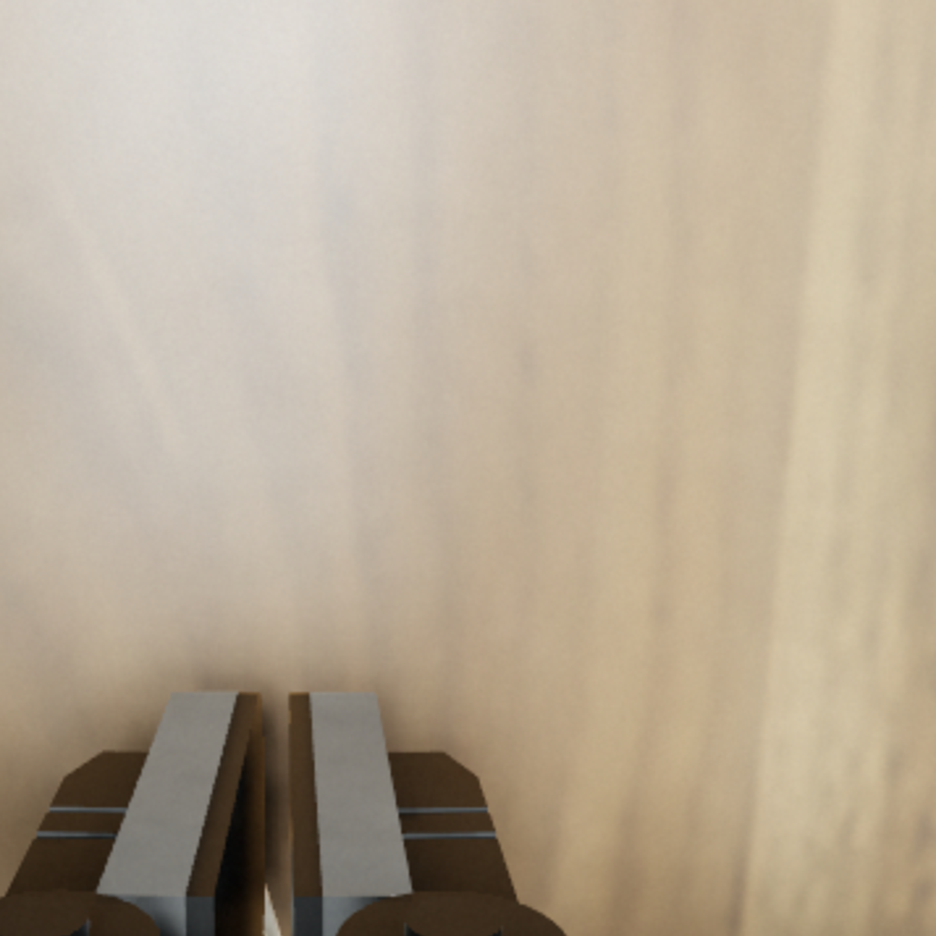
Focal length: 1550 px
[INFO] lateral correction for pixel x=302, y=145: right: 0.2 cm
[INFO] pixel x=918, y=515 left-right relation to gripper: right
[INFO] wrist image vertical delta from the gripper's centerline to pixel x=302, y=145: up: 5.1 cm
[INFO] pixel x=77, y=321 L/R of the fingertips: left
[INFO] forward distance from the gripper tips along the gripper's pointing direction to pixel x=302, y=145: 1.4 cm
[INFO] Wrist-cam up/down from the gripper axis toward pixel x=77, y=321: up
[INFO] vertical error from the gripper's centerline to pixel x=918, y=515, wrist view: up: 2.2 cm
